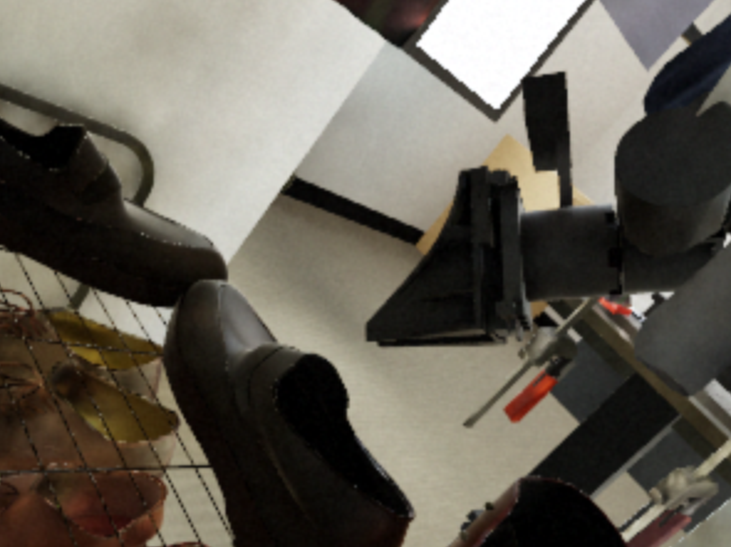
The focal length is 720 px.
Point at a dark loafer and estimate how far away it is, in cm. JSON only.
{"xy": [320, 483], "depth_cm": 44.1}
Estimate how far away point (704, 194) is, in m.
0.338
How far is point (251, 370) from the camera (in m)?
0.511
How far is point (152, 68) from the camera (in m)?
0.685
